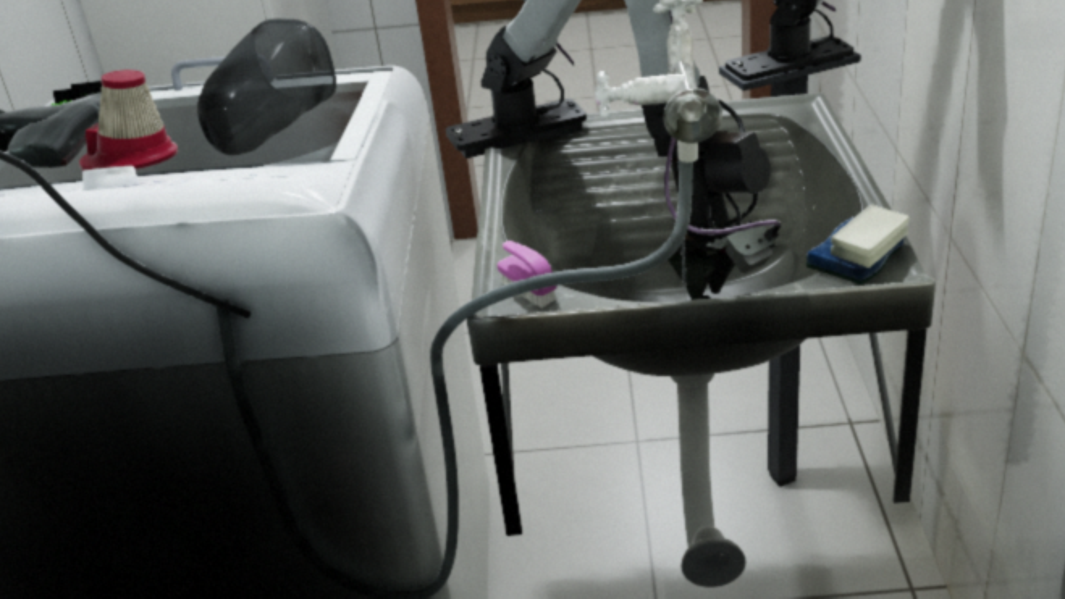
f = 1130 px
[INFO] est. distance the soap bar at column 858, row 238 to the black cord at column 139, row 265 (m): 0.78
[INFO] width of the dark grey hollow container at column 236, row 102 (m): 0.13
